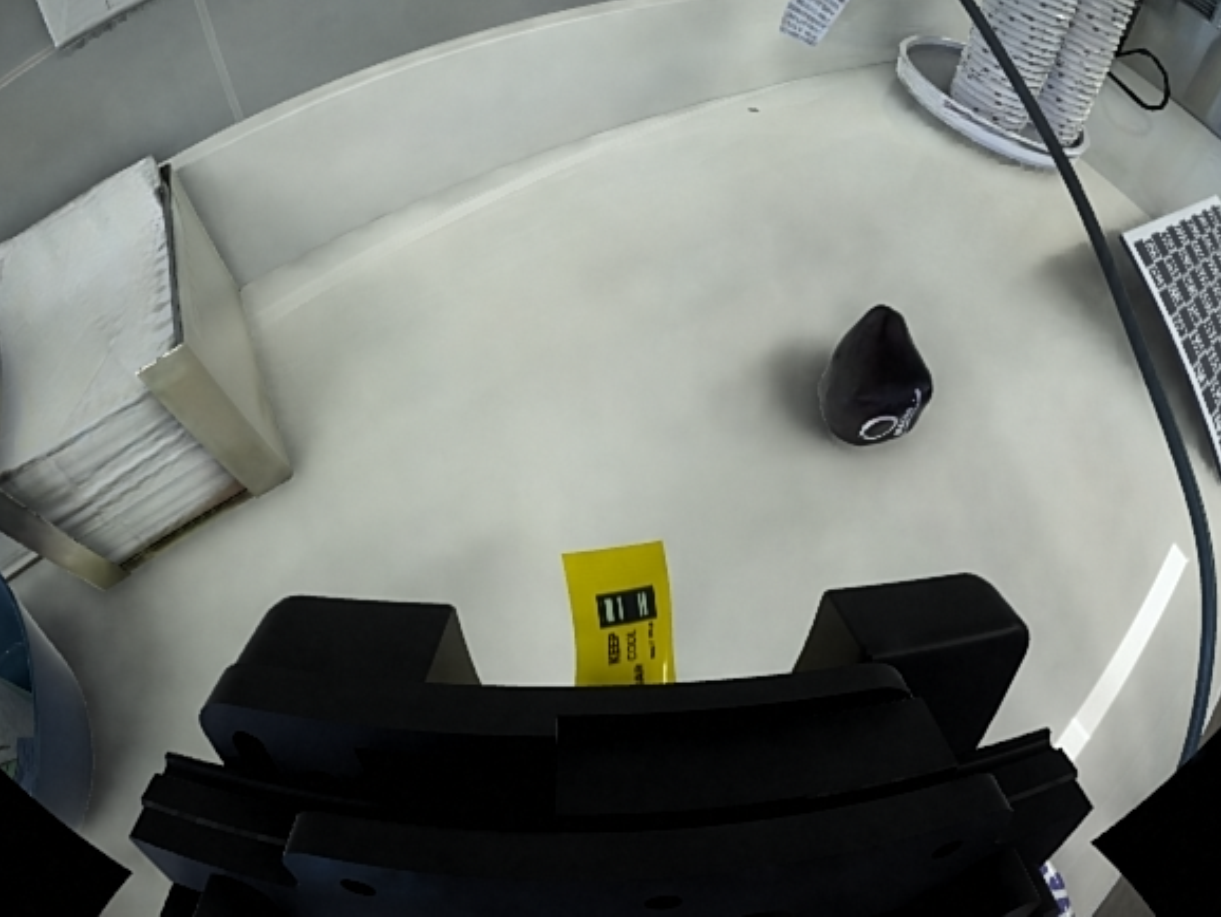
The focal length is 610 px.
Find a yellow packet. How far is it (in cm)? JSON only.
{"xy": [603, 584], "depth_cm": 16.8}
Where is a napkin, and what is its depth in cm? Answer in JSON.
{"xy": [66, 349], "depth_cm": 20.6}
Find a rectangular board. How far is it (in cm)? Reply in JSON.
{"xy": [1186, 256], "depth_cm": 34.5}
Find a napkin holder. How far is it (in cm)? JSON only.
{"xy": [214, 364], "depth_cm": 21.3}
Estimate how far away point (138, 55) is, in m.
0.21
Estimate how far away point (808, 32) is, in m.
0.38
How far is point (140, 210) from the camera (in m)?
0.23
